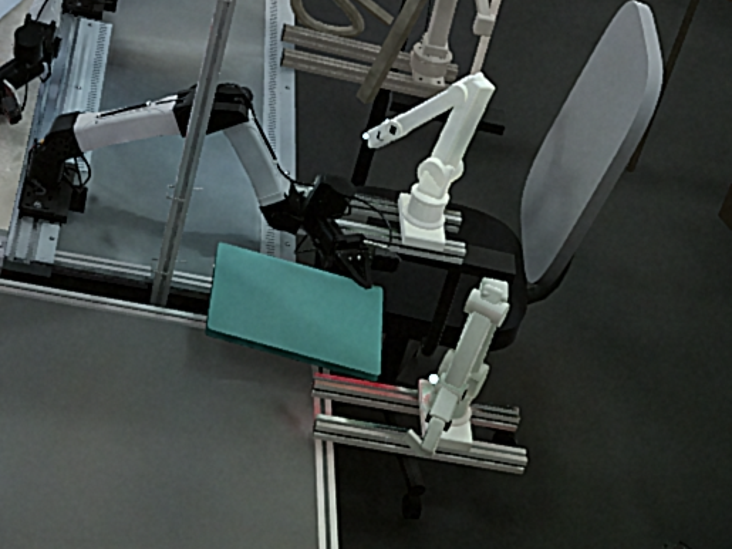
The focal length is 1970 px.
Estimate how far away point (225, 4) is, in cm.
322.9
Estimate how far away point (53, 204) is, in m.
3.651
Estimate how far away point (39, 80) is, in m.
4.055
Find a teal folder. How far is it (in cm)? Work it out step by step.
Location: (262, 322)
Edge pixels: (210, 288), (380, 335)
Apparent span = √((380 - 210)² + (335 - 288)²) = 176 px
True span ≈ 31.2 cm
Distance = focal length · true span / apparent span = 1970 · 31.2 / 176 = 349.2 cm
